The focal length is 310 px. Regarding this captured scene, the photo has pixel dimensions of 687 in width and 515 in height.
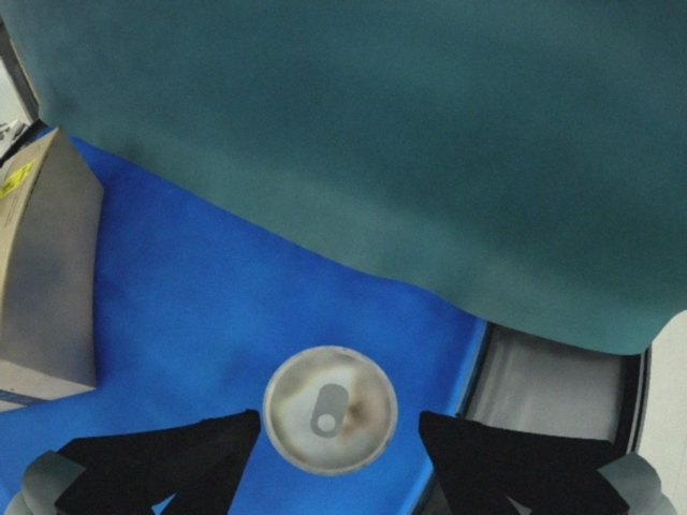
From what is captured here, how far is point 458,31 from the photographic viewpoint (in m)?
0.105

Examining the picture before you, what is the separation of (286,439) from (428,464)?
11.2 centimetres

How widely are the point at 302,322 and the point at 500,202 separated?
0.162m

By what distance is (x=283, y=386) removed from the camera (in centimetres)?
11.2

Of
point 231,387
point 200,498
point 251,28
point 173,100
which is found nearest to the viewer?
point 200,498

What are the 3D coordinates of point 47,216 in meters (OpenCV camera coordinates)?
(-0.267, -0.037, 0.183)

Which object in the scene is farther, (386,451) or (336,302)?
(336,302)

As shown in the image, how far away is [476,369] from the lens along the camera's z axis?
193mm

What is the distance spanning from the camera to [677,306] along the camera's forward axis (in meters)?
0.138

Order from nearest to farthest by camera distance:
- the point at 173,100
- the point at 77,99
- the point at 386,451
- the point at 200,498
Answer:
1. the point at 200,498
2. the point at 386,451
3. the point at 173,100
4. the point at 77,99

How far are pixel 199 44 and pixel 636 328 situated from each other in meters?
0.409

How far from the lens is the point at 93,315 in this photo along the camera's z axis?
0.736ft

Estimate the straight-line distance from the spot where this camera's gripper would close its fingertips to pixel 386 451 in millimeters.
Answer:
96

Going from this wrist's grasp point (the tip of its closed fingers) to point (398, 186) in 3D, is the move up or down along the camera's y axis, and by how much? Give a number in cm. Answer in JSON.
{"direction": "up", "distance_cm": 11.5}

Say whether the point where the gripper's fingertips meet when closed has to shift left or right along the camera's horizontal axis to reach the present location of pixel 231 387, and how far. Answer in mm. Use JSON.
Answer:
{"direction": "left", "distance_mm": 81}

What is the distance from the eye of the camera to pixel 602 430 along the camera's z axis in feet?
0.552

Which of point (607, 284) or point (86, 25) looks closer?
point (607, 284)

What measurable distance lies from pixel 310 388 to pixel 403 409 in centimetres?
11.1

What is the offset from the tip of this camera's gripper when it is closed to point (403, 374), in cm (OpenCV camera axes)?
(4.4, 1.6, 9.4)

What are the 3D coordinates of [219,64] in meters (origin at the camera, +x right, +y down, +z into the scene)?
(-0.089, -0.139, 0.178)

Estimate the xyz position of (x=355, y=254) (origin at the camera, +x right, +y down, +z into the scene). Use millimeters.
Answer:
(9, -2, 225)

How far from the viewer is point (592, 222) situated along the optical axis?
0.451 ft

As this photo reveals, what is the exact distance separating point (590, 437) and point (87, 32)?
647 millimetres

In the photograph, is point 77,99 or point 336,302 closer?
point 336,302

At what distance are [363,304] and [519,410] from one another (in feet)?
0.498

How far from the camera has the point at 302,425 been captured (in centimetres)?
10.4

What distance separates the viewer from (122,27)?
173 mm
